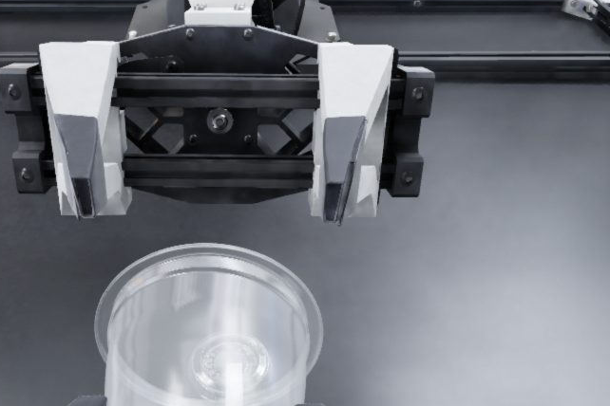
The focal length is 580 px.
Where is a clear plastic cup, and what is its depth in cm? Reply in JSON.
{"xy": [219, 400], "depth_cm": 8.2}
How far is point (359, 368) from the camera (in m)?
0.323
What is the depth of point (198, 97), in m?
0.205
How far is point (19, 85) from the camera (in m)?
0.200
